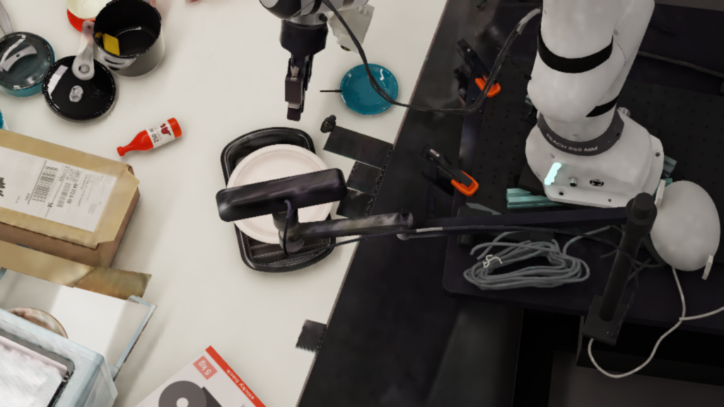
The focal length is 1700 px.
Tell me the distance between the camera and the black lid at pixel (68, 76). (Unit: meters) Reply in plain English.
2.85 metres from the camera.
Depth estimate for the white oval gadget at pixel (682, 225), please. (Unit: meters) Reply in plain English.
Roughly 2.66 metres.
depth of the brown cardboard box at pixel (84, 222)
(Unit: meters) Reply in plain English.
I'd say 2.64 metres.
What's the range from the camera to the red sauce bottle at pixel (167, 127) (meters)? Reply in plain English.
About 2.81 metres.
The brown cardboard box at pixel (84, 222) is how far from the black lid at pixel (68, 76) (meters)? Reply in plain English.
I get 0.32 metres.
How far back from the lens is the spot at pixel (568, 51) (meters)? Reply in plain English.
Maybe 2.38 metres.
